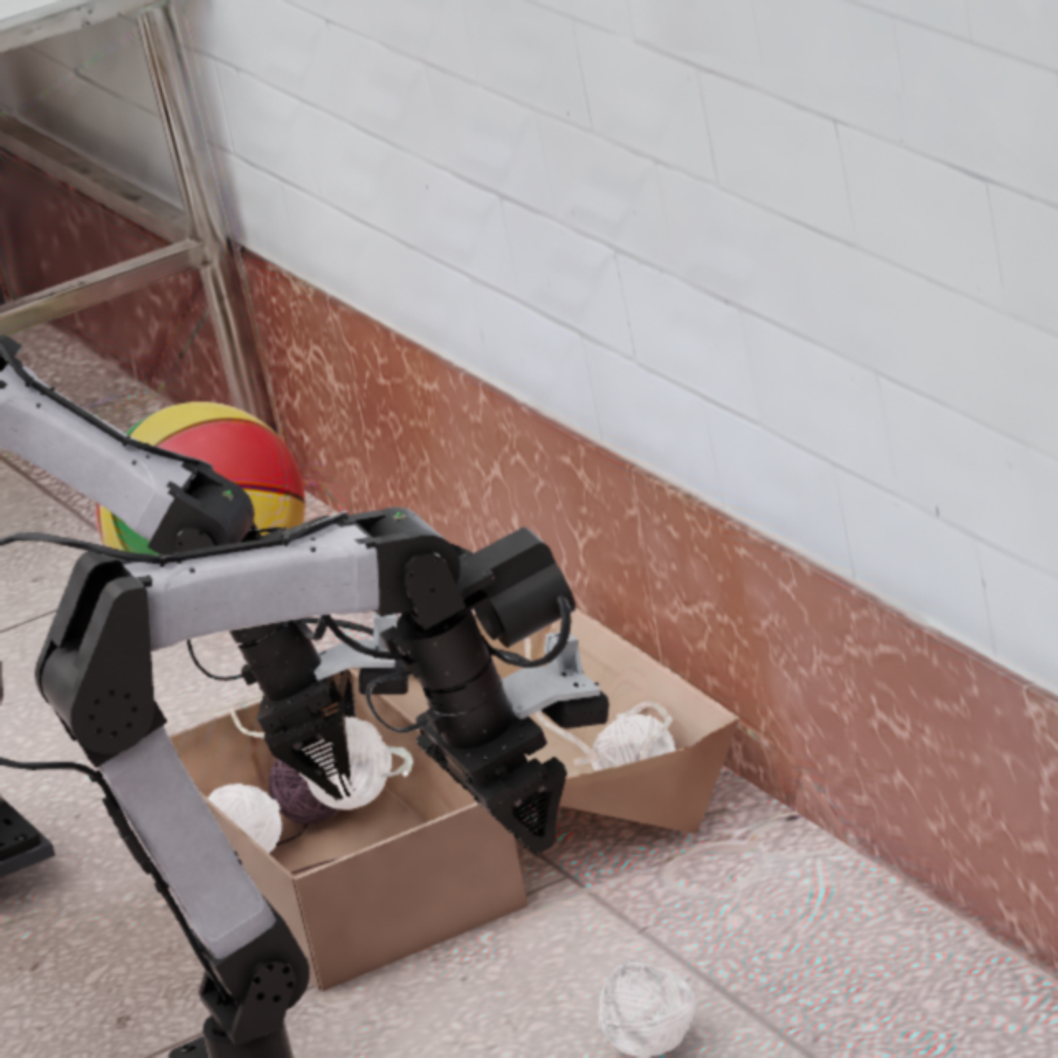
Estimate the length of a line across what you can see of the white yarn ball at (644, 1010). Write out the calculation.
True size ≈ 7.2 cm
Edge pixels: (600, 996), (688, 1025)
Size in pixels = √((688 - 600)² + (1025 - 996)²) = 93 px
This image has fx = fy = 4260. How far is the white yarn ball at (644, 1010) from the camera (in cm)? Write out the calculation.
Distance from the camera = focal length · true size / size in pixels = 4260 · 7.2 / 93 = 329.8 cm
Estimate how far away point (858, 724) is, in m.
3.447
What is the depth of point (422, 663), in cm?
316.1
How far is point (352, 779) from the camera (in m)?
3.602
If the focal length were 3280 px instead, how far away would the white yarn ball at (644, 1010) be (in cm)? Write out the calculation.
Distance from the camera = focal length · true size / size in pixels = 3280 · 7.2 / 93 = 253.9 cm
